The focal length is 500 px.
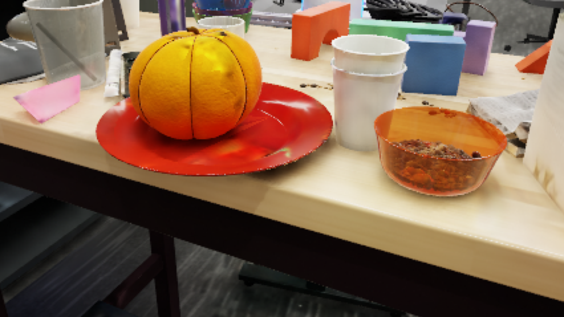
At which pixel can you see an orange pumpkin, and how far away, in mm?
(175, 93), 474 mm

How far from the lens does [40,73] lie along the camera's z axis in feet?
2.406

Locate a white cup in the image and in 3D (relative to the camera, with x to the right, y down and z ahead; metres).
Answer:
(377, 48), at (0.105, -0.121, 0.541)

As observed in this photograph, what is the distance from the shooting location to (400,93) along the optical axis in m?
0.684

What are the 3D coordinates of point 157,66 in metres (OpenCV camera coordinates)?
(-0.122, -0.090, 0.478)

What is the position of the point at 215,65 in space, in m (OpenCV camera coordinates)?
(-0.065, -0.091, 0.479)

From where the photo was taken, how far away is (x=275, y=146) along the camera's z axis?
530mm

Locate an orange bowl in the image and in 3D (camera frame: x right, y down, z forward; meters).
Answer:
(455, 173), at (0.148, 0.012, 0.428)

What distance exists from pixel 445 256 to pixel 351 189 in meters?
0.099

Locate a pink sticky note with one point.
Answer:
(48, 94)

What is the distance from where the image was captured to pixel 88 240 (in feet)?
6.440

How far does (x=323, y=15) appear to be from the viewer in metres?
0.819

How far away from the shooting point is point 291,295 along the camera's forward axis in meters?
1.718

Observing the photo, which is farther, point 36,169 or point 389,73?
point 36,169

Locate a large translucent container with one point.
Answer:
(76,53)

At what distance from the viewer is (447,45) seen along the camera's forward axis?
0.657 meters

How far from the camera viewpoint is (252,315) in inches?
64.50

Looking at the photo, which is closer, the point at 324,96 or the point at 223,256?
the point at 324,96

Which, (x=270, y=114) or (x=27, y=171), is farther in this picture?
(x=27, y=171)

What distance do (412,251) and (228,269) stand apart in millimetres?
1458

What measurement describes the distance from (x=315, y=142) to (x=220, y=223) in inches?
5.42

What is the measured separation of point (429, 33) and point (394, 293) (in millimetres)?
409
